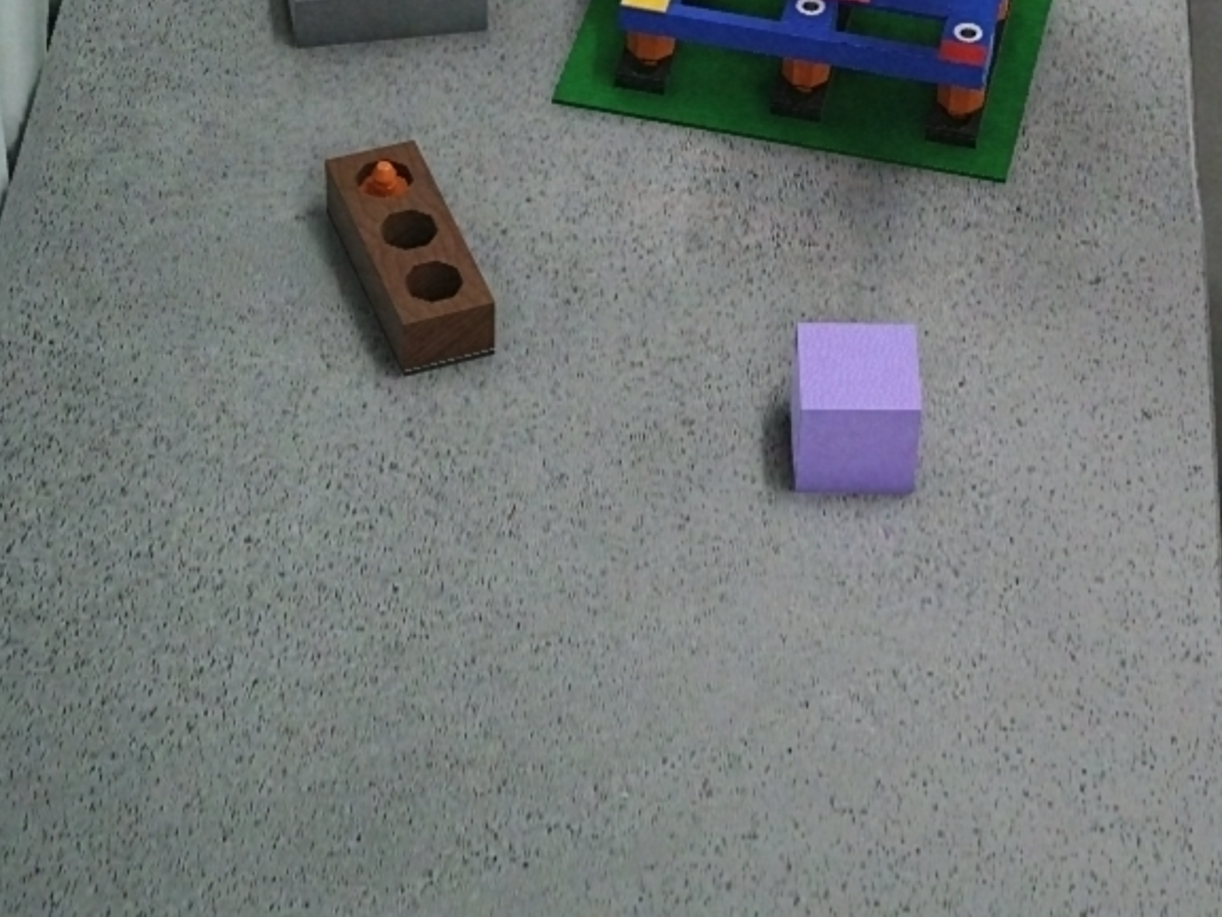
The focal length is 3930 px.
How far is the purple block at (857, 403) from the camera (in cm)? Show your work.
Actual span ~ 8.3 cm
Opposite edges: (857, 322), (857, 491)
Span in pixels = 491 - 322 = 169 px
Depth = focal length * actual span / span in pixels = 3930 * 8.3 / 169 = 193.0 cm
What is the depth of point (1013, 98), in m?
2.158
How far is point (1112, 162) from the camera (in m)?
2.133
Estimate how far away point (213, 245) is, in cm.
202.5
